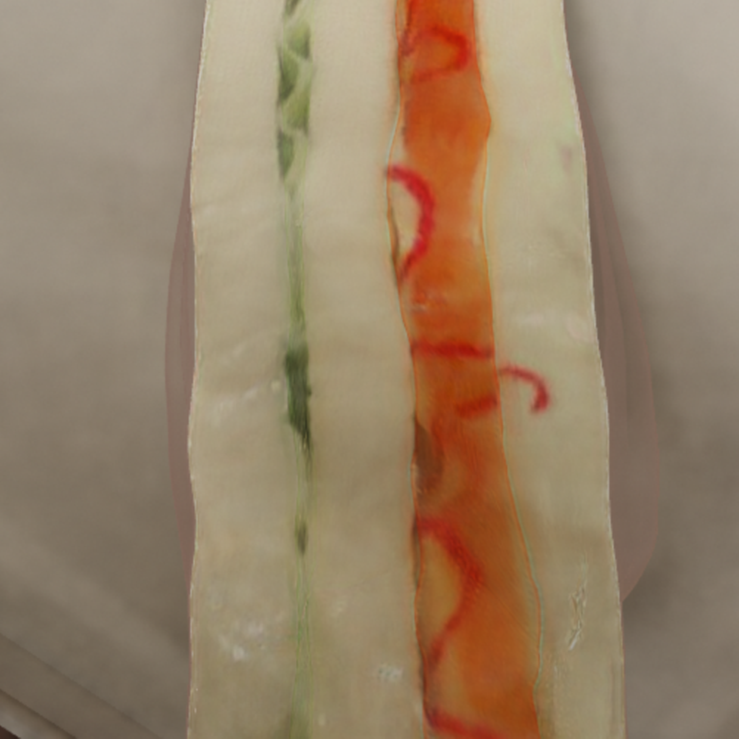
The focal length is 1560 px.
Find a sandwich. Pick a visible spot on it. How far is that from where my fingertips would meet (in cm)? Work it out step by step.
Where the fingertips would meet: pixel (337, 653), depth: about 16.1 cm
Sandwich: pixel (348, 512), depth: about 17.5 cm
Ahead = object depth - fingertip depth = 17.5 - 16.1 = 1.4 cm
Right of the fingertips: about 0.0 cm
Down from the fingertips: about -1.2 cm
Total distance = sqrt(ahead^2 + right^2 + down^2) = sqrt(1.4^2 + 0.0^2 + (-1.2)^2) = 1.8 cm
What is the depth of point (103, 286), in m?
0.253
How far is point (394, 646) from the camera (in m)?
0.168
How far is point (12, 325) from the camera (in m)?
0.255
